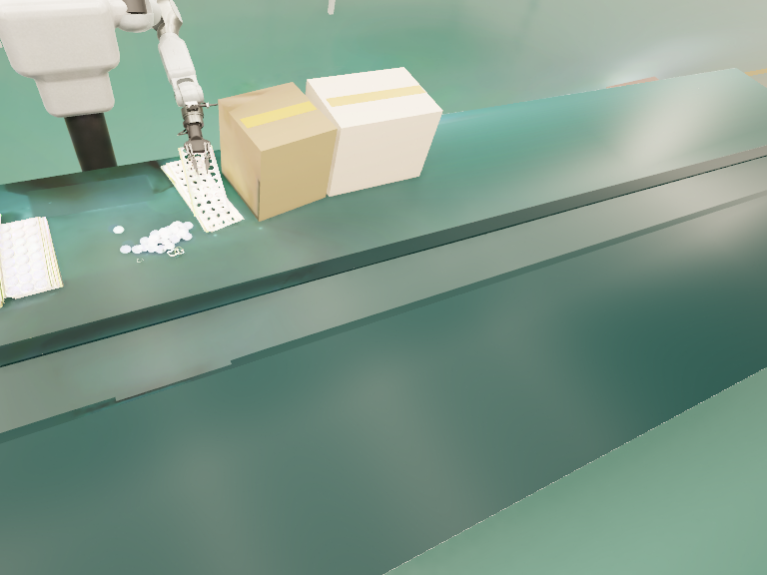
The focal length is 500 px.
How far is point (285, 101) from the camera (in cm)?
164.4
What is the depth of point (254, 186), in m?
1.63
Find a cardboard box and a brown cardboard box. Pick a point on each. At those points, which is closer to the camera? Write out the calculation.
Cardboard box: at (383, 148), depth ≈ 177.0 cm
Brown cardboard box: at (272, 149), depth ≈ 150.0 cm
Depths: 150.0 < 177.0
Answer: brown cardboard box
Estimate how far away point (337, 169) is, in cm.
174.9
